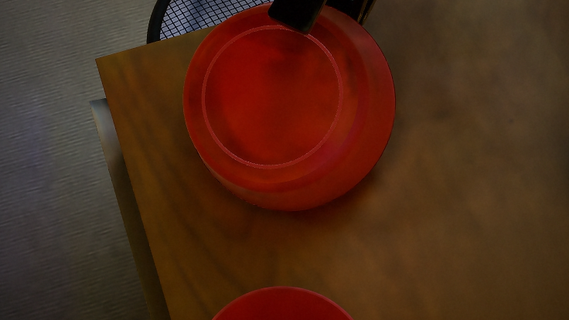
| distance camera to the red bowl located at (294, 150) | 0.5 m. |
| closer to camera (the point at (340, 48) vs the point at (90, 310)) | The point at (340, 48). |
| distance camera to the point at (131, 26) | 1.5 m. |
| the point at (244, 103) vs the point at (41, 214) farther | The point at (41, 214). |
